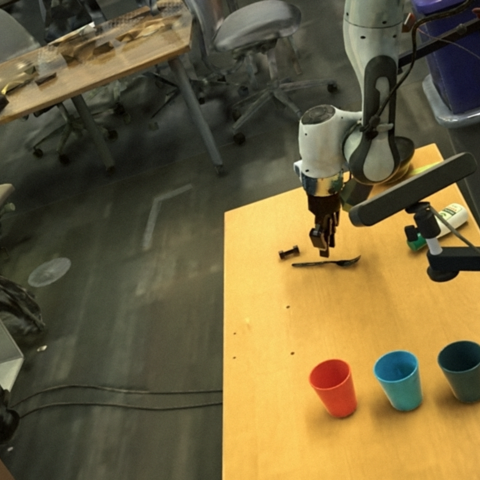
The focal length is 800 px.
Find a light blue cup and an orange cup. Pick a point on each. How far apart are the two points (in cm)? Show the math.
Light blue cup: at (392, 365), depth ≈ 143.4 cm
Orange cup: at (339, 397), depth ≈ 142.1 cm
Gap in the image plane ≈ 11.1 cm
Depth gap = 143.4 - 142.1 = 1.3 cm
Distance = sqrt(gap in the image plane^2 + depth gap^2) = sqrt(11.1^2 + 1.3^2) = 11.2 cm
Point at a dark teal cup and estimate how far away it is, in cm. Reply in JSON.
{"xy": [456, 358], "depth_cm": 139.7}
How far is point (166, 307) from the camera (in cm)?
337.8
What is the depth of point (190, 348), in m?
3.08
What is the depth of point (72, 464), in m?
2.78
